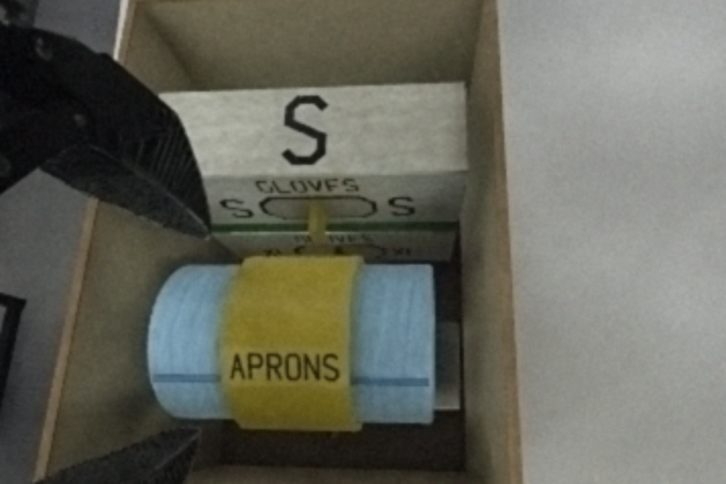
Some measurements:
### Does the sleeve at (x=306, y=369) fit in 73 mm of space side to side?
Yes

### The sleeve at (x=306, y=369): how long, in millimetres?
70

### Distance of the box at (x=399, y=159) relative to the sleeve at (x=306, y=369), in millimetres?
94

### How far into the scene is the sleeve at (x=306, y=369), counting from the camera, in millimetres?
169

